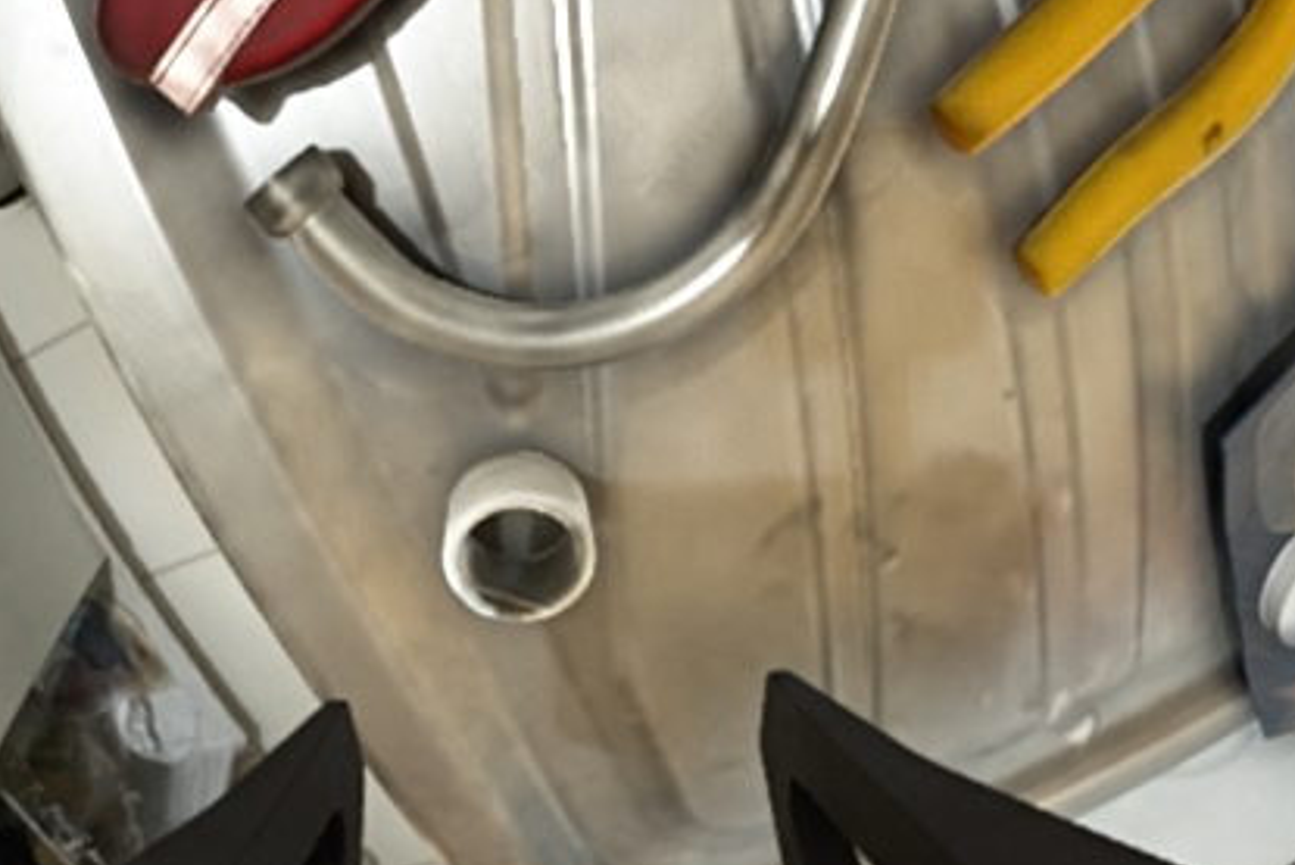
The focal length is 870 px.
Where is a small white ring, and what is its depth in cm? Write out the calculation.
Location: (557, 585)
Endpoints: (518, 449), (518, 621)
Apparent size = 621 - 449 = 172 px
Real size: about 3.5 cm
Depth = focal length * real size / apparent size = 870 * 3.5 / 172 = 17.7 cm
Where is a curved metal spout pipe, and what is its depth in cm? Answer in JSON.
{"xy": [819, 126], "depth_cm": 14.5}
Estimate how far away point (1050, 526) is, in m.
0.20
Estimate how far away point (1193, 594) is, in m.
0.22
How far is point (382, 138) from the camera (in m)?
0.15
